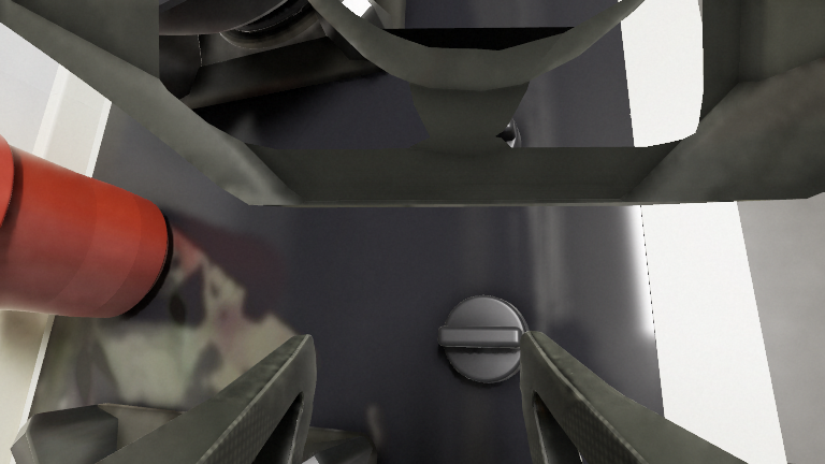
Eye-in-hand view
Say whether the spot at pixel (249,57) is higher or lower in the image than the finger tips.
The spot at pixel (249,57) is higher in the image.

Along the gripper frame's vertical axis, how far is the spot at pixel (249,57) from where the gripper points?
That's 0.051 metres up, gripper frame.

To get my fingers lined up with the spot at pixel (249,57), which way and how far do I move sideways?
Roughly 0.129 metres to the left for the spot at pixel (249,57).

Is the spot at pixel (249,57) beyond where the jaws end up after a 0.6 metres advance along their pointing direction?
No.

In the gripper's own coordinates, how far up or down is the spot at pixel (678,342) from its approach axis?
For the arm to point straight at the spot at pixel (678,342), its up/down shift in the end effector's frame is 0.063 metres down.

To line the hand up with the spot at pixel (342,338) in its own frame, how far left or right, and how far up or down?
To line the gripper up with the spot at pixel (342,338) in its own frame, it should move 0.045 metres to the left and 0.098 metres down.

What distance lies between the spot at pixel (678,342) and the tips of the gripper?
Around 0.161 metres to the spot at pixel (678,342).

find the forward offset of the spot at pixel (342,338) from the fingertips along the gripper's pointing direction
Close to 0.117 metres.

